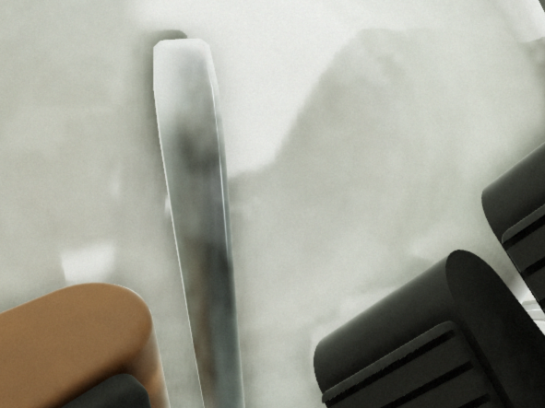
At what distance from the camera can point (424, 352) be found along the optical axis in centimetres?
7.3

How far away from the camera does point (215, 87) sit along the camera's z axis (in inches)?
3.05

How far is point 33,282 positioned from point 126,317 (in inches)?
1.10

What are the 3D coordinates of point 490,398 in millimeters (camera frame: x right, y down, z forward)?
(22, 20, 68)

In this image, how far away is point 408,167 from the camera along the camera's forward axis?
95 millimetres

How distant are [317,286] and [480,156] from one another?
1.33 inches

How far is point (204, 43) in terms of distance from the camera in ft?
0.249

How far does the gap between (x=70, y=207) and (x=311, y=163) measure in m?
0.032

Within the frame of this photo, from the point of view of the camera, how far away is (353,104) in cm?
8.9

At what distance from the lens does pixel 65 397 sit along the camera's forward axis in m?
0.068

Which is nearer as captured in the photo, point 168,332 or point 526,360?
point 526,360

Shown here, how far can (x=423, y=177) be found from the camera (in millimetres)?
95

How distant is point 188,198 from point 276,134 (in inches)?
0.62

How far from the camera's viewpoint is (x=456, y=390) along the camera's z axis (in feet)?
0.228

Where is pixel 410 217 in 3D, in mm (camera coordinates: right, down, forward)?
(20, 2, 100)

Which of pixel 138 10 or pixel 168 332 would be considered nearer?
pixel 138 10

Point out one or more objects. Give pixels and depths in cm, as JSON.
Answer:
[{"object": "teaspoon", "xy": [192, 77], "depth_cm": 7.7}]
